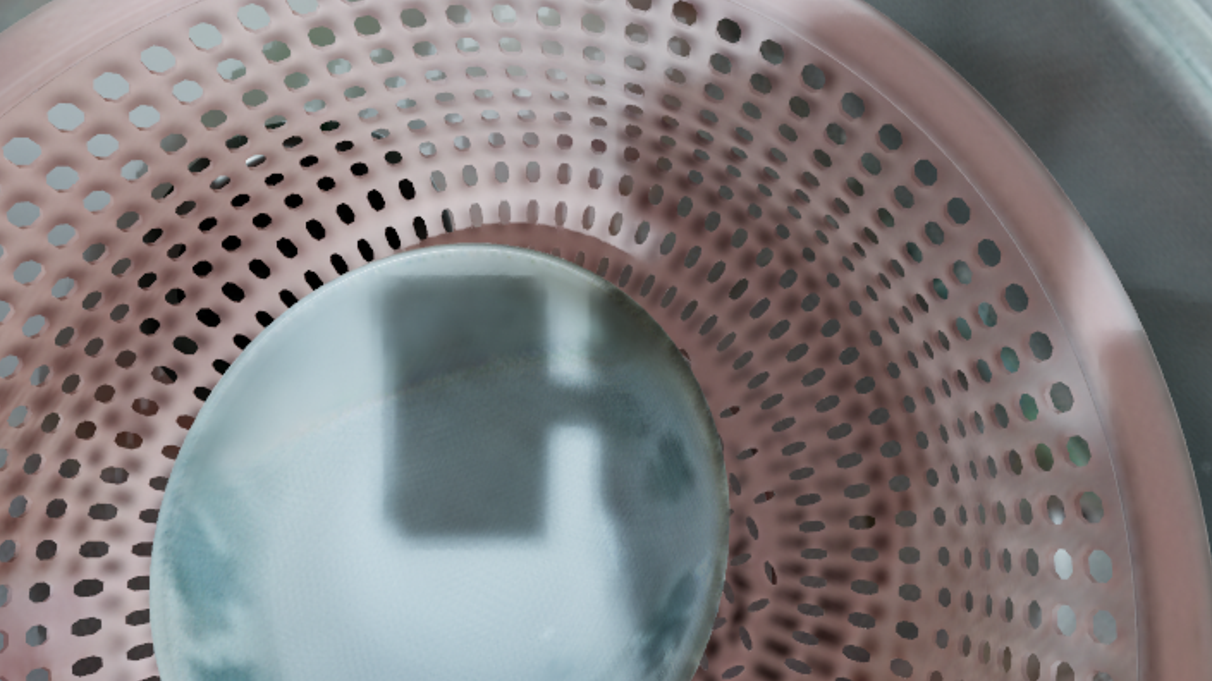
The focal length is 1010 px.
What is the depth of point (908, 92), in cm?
20.8
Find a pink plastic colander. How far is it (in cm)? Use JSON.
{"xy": [1123, 392], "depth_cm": 19.1}
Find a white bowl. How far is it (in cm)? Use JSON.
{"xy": [416, 616], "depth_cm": 25.8}
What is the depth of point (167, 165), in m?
0.24
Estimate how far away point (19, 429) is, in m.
0.24
